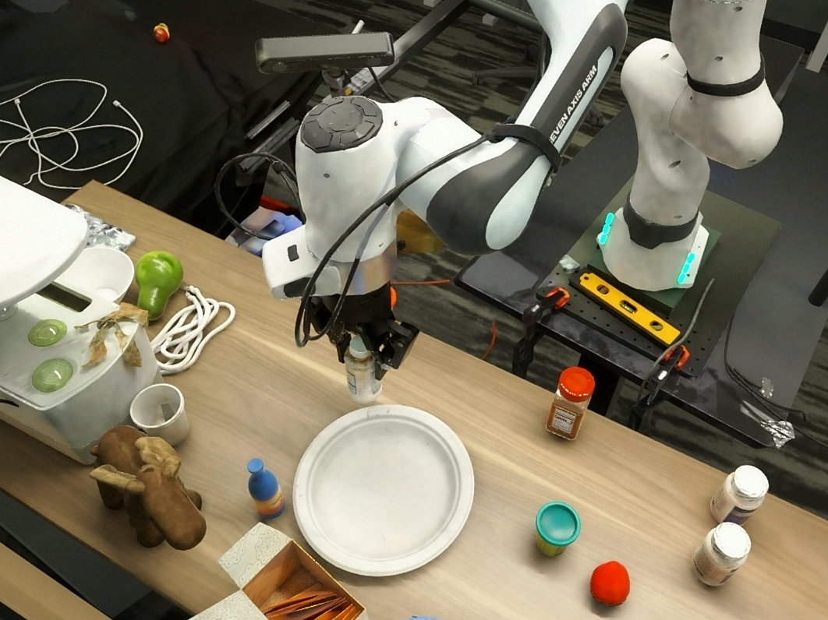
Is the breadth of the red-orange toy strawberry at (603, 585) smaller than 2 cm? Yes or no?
no

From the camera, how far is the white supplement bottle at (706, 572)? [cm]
about 79.4 cm

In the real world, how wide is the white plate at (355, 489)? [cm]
about 21.6 cm

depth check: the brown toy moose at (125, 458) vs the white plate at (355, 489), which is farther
the white plate

